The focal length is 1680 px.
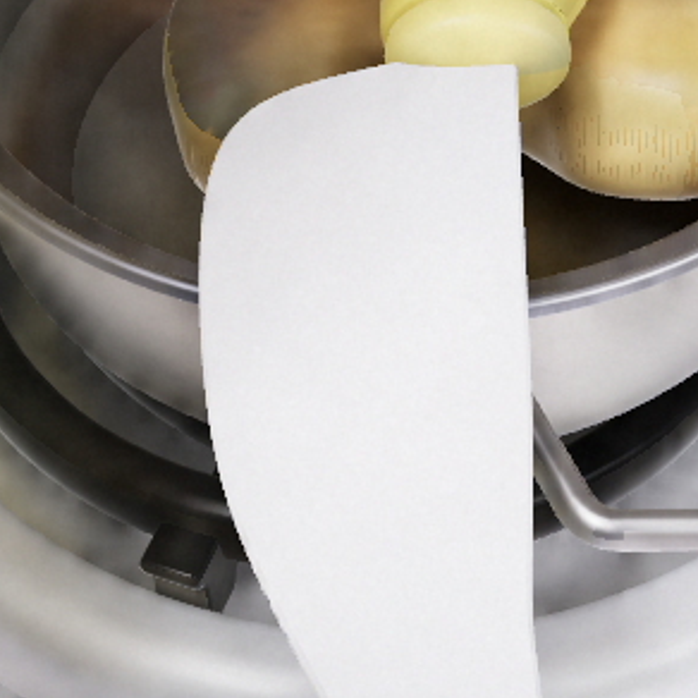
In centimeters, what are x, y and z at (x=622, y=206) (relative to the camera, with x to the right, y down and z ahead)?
(2.9, -1.5, 17.7)

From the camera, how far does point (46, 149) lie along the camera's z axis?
0.18 metres

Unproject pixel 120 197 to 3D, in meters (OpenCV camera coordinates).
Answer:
(-0.024, -0.016, 0.181)

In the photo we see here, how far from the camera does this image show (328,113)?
5.71 inches

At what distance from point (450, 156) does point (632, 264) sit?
1.7 centimetres

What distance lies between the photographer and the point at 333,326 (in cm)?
12.6

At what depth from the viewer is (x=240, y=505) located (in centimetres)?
11.5

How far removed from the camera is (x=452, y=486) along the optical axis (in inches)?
4.49

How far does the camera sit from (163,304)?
14.5 centimetres

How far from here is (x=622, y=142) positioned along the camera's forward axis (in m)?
0.16

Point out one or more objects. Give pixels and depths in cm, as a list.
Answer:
- white utensil (345, 519): 11.3 cm

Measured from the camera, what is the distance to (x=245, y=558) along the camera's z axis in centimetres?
15.9

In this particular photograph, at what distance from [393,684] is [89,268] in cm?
5.9
